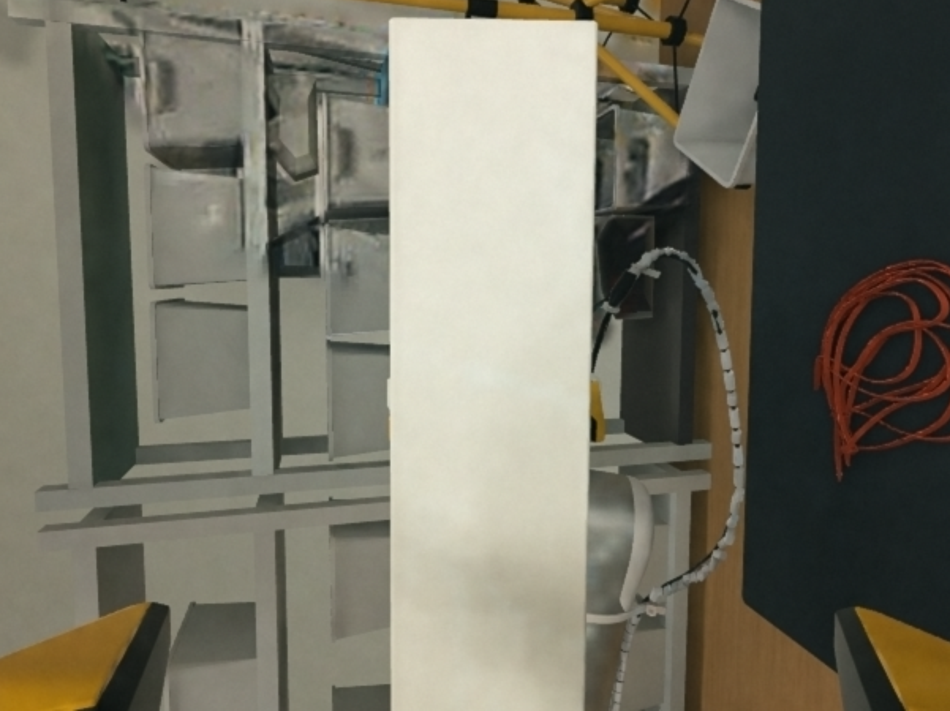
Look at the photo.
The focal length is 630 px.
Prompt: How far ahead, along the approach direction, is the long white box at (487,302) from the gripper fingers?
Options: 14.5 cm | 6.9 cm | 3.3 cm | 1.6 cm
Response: 6.9 cm

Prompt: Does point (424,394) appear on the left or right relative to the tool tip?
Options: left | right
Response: left

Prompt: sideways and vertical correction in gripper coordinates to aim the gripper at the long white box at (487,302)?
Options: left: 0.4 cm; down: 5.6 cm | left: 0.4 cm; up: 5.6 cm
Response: left: 0.4 cm; up: 5.6 cm

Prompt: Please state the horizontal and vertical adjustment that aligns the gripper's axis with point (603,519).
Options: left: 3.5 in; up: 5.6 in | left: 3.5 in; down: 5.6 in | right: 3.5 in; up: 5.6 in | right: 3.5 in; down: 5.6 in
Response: right: 3.5 in; down: 5.6 in

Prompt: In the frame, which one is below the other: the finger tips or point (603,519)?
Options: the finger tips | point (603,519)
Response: the finger tips

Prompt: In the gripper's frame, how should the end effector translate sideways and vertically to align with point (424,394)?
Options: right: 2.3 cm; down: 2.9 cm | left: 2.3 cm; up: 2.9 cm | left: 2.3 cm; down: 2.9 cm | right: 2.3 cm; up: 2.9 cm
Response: left: 2.3 cm; up: 2.9 cm

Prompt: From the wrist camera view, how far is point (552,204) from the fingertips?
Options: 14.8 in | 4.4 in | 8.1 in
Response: 4.4 in

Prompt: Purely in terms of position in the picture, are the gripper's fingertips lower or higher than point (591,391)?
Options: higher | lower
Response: lower

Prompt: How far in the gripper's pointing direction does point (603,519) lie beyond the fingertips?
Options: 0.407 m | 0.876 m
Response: 0.407 m

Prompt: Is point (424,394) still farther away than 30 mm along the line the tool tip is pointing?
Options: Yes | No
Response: Yes

